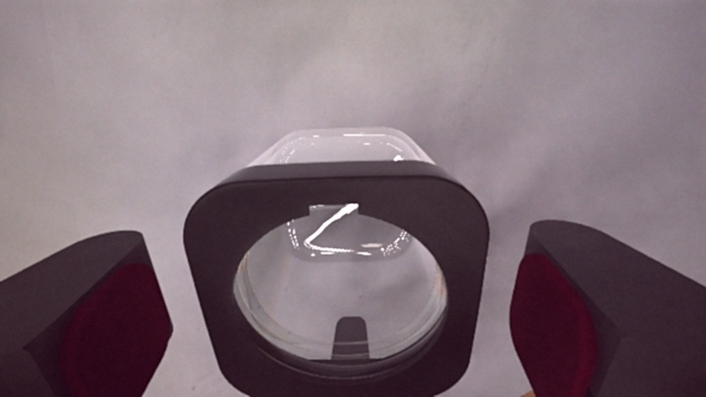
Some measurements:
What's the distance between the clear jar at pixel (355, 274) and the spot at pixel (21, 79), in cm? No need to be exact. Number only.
18

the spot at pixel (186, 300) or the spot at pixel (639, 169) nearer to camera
spot at pixel (639, 169)

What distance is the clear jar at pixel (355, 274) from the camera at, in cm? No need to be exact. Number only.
15

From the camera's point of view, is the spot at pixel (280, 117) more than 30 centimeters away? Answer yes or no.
no

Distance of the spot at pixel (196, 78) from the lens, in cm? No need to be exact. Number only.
13

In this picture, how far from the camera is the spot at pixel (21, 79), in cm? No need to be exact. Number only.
13

